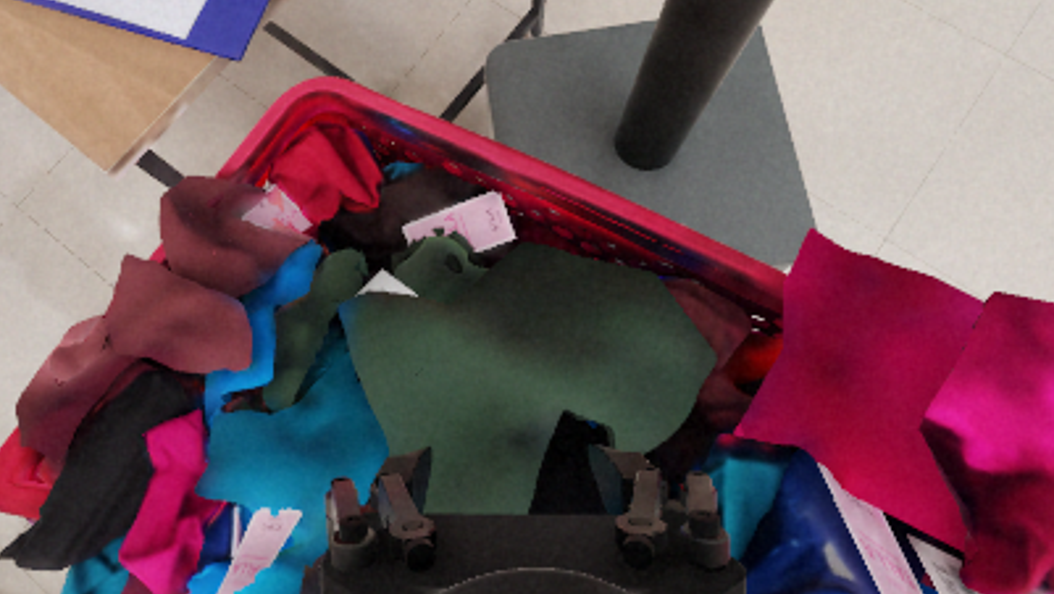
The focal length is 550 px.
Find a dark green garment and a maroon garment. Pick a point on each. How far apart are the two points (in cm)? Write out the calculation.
Dark green garment: pixel (537, 311), depth ≈ 34.7 cm
Maroon garment: pixel (159, 321), depth ≈ 40.8 cm
Offset in the image plane ≈ 27.6 cm
Depth offset = 40.8 - 34.7 = 6.1 cm
Total distance = sqrt(offset in the image plane^2 + depth offset^2) = sqrt(27.6^2 + 6.1^2) = 28.3 cm
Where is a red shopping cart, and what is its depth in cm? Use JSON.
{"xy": [716, 264], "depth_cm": 39.3}
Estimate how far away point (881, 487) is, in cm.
27.9
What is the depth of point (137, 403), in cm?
39.0
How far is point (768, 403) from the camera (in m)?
0.311
